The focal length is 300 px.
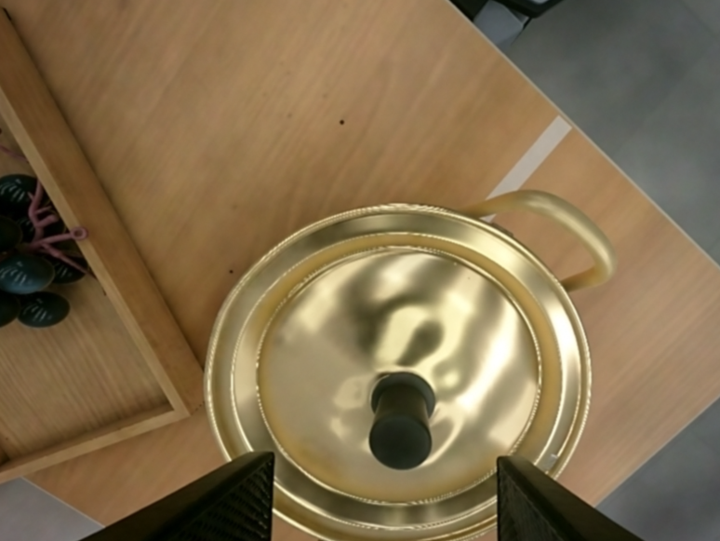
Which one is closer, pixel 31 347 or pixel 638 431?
pixel 638 431

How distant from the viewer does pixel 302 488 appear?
15.8cm

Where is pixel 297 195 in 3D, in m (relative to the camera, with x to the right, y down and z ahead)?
(-0.036, -0.050, 0.196)

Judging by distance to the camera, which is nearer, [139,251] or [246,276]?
[246,276]

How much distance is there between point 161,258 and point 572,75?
41.53 inches

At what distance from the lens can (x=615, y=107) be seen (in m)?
0.729

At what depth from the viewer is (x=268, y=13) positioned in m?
0.171

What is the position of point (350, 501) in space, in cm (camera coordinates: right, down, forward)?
(-0.1, 11.4, 16.1)

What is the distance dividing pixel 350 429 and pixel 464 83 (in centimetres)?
19.5

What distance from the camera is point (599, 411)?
201 mm

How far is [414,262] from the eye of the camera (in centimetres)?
12.5

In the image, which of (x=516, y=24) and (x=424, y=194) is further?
(x=516, y=24)

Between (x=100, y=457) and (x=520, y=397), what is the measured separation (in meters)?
0.307

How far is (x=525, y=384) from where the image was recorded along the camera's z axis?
0.131 m

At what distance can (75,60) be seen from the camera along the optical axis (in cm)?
19.6

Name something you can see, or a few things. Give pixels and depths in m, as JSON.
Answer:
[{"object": "gold pot lid", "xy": [429, 379], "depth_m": 0.128}]

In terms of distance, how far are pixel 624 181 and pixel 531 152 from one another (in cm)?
6.3

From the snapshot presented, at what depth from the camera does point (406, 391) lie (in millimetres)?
123
